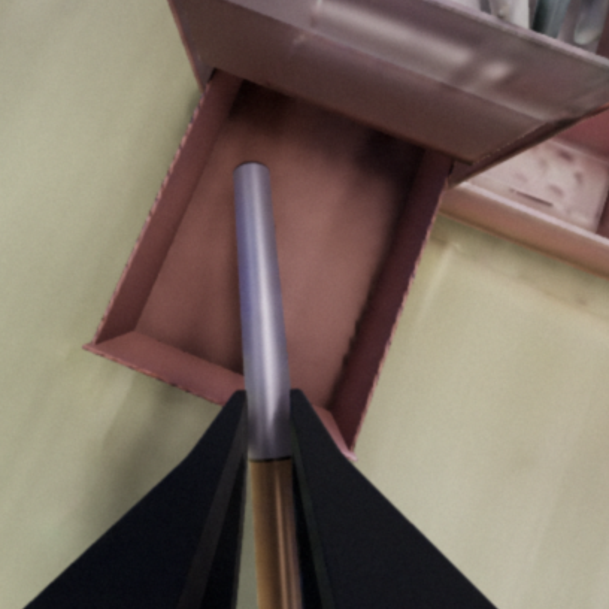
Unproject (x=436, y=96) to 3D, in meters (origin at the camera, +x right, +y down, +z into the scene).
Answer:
(0.032, -0.051, 0.088)

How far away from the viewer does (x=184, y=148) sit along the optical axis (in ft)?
0.40

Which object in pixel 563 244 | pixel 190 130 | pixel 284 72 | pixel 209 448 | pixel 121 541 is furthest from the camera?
pixel 563 244

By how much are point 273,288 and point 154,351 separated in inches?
2.20

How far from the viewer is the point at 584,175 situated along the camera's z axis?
0.18 m

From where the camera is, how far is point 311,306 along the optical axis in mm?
164

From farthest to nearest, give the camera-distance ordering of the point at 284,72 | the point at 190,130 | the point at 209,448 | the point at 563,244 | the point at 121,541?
the point at 563,244
the point at 190,130
the point at 284,72
the point at 209,448
the point at 121,541

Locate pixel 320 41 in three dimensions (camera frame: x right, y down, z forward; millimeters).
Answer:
(4, -62, 80)

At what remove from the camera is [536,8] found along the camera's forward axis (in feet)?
0.25

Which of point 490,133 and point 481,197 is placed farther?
point 481,197

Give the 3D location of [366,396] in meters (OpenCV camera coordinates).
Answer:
(0.019, 0.027, 0.133)

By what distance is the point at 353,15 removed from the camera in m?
0.07

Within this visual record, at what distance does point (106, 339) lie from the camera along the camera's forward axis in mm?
130

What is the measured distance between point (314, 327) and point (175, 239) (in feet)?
0.23

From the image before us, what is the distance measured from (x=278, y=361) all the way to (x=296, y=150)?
0.09m

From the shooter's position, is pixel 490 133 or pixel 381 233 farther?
pixel 381 233

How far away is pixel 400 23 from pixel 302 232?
0.10 metres

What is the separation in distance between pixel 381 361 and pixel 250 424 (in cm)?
4.6

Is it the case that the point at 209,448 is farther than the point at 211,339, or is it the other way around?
the point at 211,339

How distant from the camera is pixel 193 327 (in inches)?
6.29

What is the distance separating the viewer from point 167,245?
15.2 centimetres

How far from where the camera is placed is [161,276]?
15.7 cm

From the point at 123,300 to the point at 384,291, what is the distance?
0.10m
